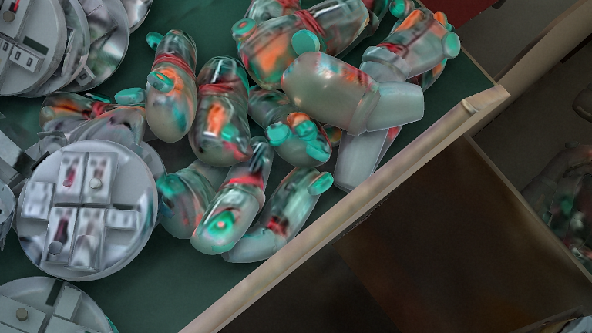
**Question:** the grey round disc at (95,182) broader than 20 centimetres
Answer yes or no.
**Answer:** No

**Question:** What's the range from the camera to the grey round disc at (95,182)?
**Answer:** 73.5 centimetres

